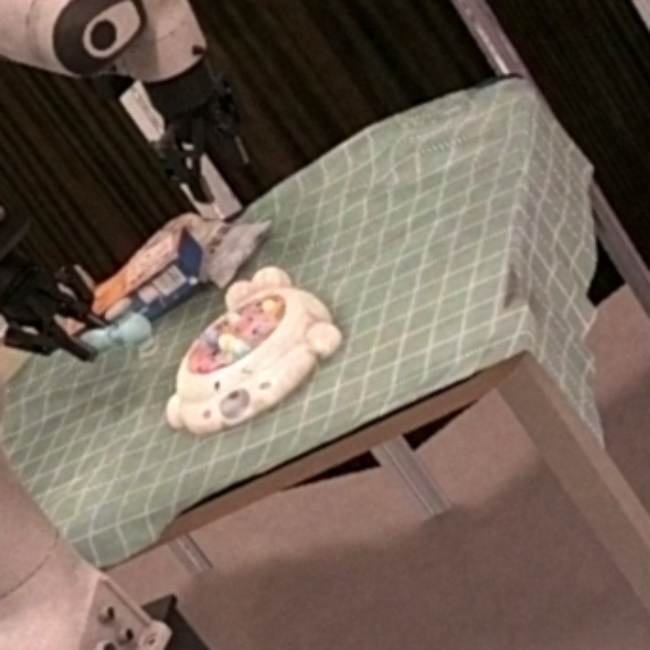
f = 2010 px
How far does the blue toy hammer seen at (138, 326) sit from the white mole toy seen at (259, 377)?
Answer: Approximately 0.16 meters.
How far does the point at (97, 375) sit from the point at (447, 123)?
Answer: Approximately 0.56 meters.
How far does the point at (189, 283) sit from the point at (17, 4)?
Answer: Approximately 0.63 meters.
How far does the point at (8, 243) sit from the point at (144, 439)?
Answer: Approximately 0.28 meters.
Depth reading at the blue toy hammer seen at (138, 326)?
Answer: Roughly 2.29 meters.
Distance of the point at (8, 243) from the lens?
Answer: It's roughly 2.33 meters from the lens.
Depth ordering question: the white mole toy seen at (259, 377) in front of the point at (441, 108) relative to the camera? (Y/N)
Answer: Y
